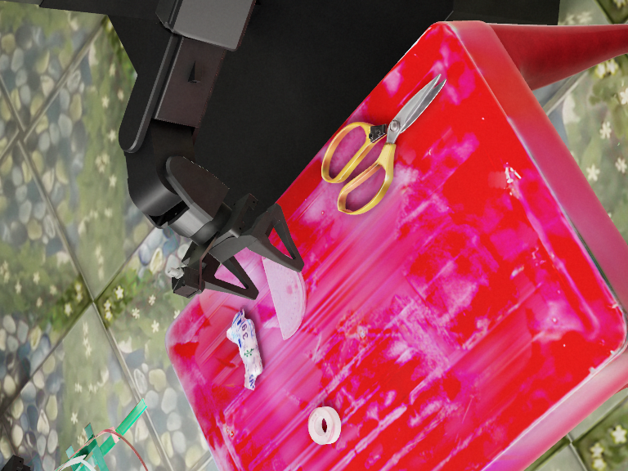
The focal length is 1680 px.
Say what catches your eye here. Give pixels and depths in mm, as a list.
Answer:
- translucent protractor [290,315]: 1980 mm
- pale pink tape roll [329,432]: 1915 mm
- small white packet [239,324]: 2032 mm
- yellow handled scissors [412,110]: 1828 mm

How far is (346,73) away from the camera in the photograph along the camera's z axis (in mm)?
2273

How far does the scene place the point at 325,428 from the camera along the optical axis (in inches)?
76.36

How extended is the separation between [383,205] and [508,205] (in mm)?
182

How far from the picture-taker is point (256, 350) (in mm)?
2014

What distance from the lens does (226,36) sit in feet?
6.068

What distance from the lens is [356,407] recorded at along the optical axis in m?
1.903

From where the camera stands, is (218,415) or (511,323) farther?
(218,415)

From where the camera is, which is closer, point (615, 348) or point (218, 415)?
point (615, 348)

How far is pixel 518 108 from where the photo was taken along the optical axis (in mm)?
1761

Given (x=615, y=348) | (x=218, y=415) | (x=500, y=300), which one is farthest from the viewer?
(x=218, y=415)

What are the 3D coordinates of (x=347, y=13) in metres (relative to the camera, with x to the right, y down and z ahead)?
(0.046, -0.300, 2.271)

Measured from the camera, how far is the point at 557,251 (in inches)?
66.63

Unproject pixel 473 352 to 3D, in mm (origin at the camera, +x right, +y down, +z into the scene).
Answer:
(169, 124, 1774)

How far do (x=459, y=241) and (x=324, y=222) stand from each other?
0.690 ft

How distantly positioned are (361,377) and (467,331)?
0.171 metres

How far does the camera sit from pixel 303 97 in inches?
91.95

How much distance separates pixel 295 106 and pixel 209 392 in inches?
18.34
